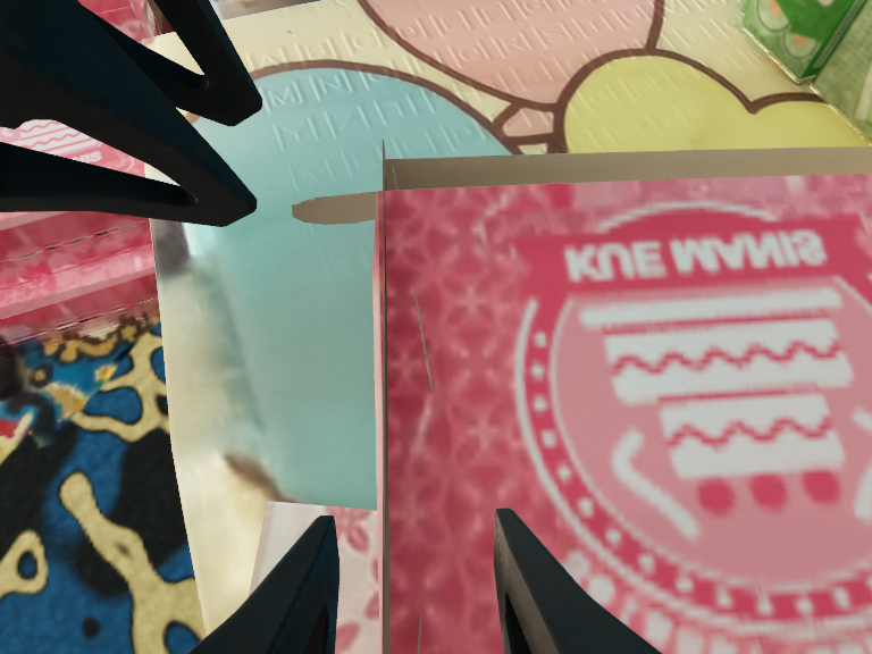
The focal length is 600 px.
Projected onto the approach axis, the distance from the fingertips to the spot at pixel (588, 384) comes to 43 mm.
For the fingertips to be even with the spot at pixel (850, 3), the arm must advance 217 mm.
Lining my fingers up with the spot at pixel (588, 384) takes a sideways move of 45 mm right.
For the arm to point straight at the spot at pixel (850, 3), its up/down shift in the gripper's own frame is 103 mm up.
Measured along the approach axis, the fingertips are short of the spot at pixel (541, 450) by 31 mm.
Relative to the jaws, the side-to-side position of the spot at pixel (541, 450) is 31 mm right.
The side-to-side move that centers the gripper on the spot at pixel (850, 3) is 203 mm right.
